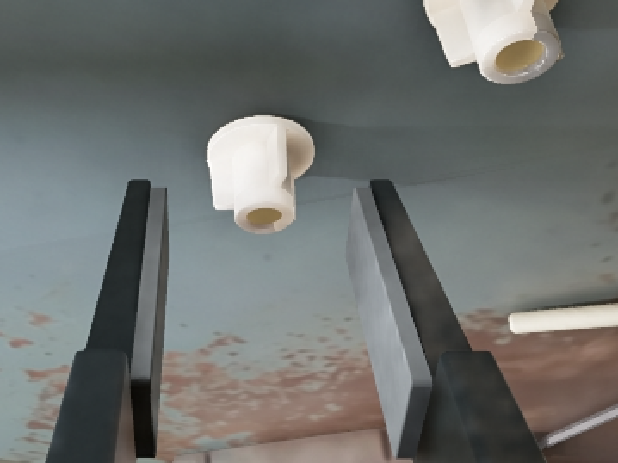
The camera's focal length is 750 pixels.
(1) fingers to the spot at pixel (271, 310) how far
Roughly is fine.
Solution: about 9 centimeters
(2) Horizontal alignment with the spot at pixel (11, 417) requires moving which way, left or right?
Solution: left
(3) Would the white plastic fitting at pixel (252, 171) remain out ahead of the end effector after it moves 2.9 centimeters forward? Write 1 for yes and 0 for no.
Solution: 0
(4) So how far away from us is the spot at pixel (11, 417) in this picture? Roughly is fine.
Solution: about 31 centimeters
